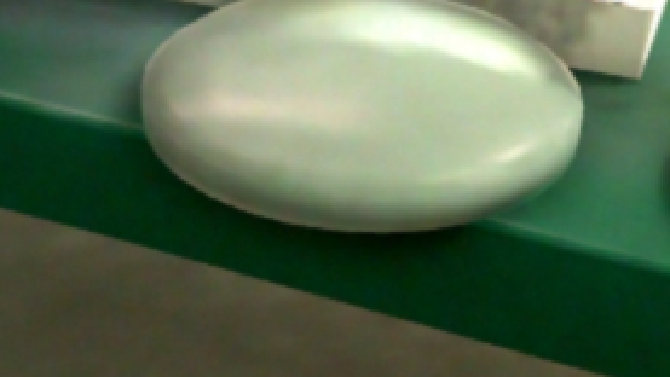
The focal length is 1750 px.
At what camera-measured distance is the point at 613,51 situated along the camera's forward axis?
0.39 m

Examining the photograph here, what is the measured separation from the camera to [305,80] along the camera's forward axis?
0.35m

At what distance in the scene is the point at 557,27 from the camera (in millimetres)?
395

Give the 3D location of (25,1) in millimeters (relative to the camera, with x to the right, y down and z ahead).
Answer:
(-74, -45, 418)

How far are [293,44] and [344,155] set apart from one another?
3.8 centimetres

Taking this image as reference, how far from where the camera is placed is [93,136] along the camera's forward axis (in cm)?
37.1

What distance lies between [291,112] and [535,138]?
0.160ft

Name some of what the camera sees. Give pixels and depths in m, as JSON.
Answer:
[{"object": "pale rounded disc", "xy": [378, 124], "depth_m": 0.342}]

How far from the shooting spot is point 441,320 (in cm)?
35.7

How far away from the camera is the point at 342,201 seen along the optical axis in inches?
13.08

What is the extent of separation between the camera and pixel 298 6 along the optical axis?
38.4cm

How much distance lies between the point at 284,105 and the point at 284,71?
1.2cm

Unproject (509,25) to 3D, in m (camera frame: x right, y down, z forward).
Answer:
(0.039, -0.036, 0.390)

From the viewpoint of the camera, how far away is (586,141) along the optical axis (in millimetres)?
371
